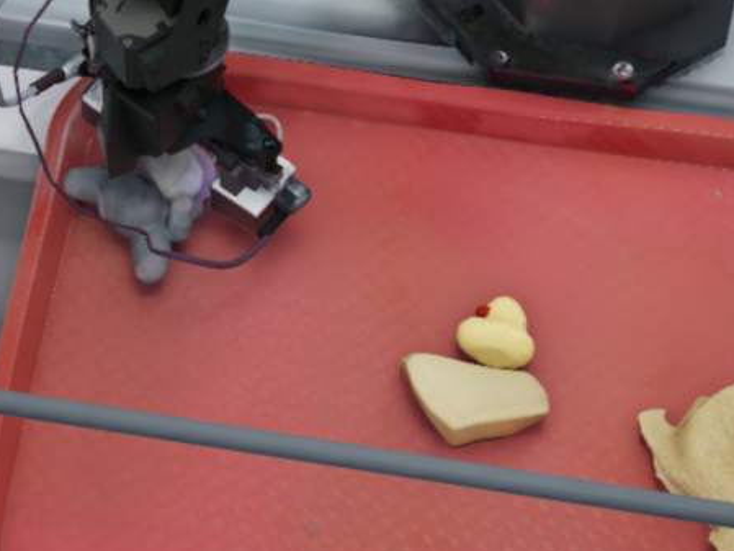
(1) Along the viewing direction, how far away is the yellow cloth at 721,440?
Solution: 1.35 metres
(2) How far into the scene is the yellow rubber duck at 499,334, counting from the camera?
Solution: 1.37 metres
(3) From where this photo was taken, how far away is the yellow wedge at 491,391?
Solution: 1.36 metres
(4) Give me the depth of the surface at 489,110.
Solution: 1.45 metres
